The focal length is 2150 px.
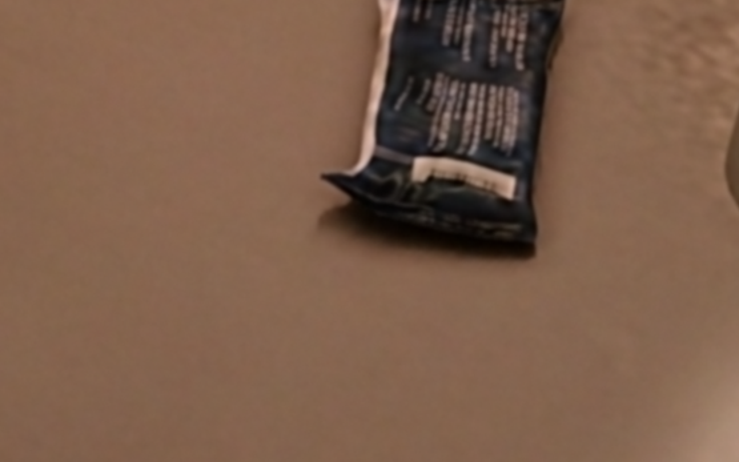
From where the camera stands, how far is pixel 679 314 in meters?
0.639

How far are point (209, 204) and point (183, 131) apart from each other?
0.033 metres

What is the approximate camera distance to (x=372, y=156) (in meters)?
0.661

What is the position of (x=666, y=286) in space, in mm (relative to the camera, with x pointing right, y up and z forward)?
(89, -17, 646)

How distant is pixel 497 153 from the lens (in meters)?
0.663

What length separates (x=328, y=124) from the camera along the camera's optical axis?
689 mm

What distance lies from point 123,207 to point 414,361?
0.108 metres

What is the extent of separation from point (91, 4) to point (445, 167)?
0.147 m

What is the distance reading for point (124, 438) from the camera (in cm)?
61.1

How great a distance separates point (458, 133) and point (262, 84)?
0.239 feet

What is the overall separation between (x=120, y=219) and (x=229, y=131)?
4.9 centimetres

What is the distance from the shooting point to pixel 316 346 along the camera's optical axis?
0.631 metres

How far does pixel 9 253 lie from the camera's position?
0.655 metres

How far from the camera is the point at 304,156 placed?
680 millimetres

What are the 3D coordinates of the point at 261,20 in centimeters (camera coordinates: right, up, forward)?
(-3.6, 7.1, 72.0)

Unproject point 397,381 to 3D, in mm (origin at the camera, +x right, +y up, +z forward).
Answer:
(8, -44, 623)

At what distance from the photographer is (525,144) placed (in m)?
0.666

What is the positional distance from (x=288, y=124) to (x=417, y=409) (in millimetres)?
119
